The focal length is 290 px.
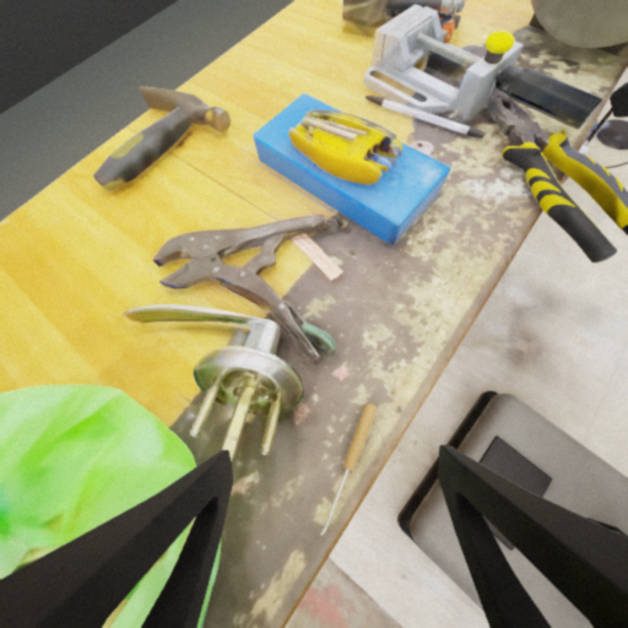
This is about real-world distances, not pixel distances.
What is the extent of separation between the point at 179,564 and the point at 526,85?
413mm

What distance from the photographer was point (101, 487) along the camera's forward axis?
146mm

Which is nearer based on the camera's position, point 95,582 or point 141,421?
point 95,582

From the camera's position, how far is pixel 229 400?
8.24 inches

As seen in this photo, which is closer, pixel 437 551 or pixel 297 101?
pixel 297 101

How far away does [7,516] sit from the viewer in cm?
15.4

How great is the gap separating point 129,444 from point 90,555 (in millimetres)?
111

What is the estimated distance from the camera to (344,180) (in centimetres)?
25.5

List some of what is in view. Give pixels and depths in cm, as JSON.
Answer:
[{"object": "blue block", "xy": [417, 180], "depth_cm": 25.0}, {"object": "locking pliers", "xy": [198, 268], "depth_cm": 25.1}, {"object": "chrome door handle", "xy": [252, 389], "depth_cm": 18.0}]

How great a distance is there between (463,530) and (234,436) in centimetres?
11.5

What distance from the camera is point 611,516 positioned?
2.273ft

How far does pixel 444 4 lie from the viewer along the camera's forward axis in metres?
0.327

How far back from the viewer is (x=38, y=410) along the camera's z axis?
145 millimetres

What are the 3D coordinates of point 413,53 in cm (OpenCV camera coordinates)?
(11.1, -29.1, 32.7)

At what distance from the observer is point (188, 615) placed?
76 millimetres

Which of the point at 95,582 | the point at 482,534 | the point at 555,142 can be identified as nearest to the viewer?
the point at 95,582

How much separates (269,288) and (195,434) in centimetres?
11.9

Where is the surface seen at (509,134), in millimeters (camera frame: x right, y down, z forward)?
(197, -181, 295)
